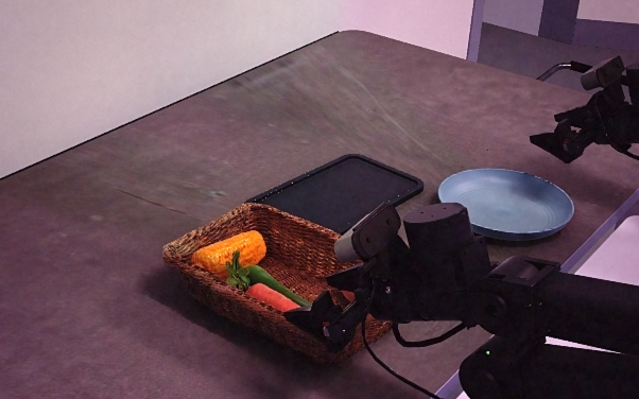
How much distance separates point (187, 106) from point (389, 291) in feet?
2.955

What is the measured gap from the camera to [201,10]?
1.875 meters

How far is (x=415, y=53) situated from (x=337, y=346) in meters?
1.213

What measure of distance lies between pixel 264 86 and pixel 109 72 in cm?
34.9

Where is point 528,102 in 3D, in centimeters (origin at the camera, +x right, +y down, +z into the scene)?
(39.3, -18.3, 198.9)

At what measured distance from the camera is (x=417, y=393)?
1.209 metres

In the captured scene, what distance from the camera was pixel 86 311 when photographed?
4.311ft

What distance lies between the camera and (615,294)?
3.090 feet

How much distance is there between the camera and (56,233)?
1.473 meters

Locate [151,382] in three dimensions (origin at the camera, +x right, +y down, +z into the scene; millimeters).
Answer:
(-191, 208, 1199)

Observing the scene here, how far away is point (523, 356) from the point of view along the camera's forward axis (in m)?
1.017

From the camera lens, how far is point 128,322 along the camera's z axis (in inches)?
51.15

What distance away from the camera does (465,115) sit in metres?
1.919

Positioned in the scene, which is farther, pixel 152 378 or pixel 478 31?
pixel 478 31

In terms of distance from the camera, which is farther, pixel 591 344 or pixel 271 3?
pixel 271 3

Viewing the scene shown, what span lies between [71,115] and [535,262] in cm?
92.6

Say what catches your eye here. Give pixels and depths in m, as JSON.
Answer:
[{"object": "blue plate", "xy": [491, 200], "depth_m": 1.623}]

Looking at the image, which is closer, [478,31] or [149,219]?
[149,219]
